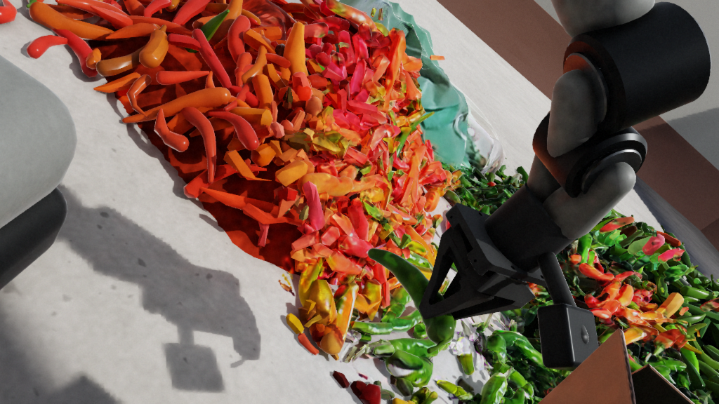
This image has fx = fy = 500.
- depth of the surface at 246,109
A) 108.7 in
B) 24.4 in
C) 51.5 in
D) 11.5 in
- B) 24.4 in
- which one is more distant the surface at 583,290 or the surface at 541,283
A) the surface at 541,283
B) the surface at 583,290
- B) the surface at 583,290
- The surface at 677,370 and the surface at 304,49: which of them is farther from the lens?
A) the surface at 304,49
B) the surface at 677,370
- B) the surface at 677,370
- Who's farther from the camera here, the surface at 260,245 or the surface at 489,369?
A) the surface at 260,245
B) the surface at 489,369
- B) the surface at 489,369
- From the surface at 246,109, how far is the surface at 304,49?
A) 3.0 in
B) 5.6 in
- B) 5.6 in
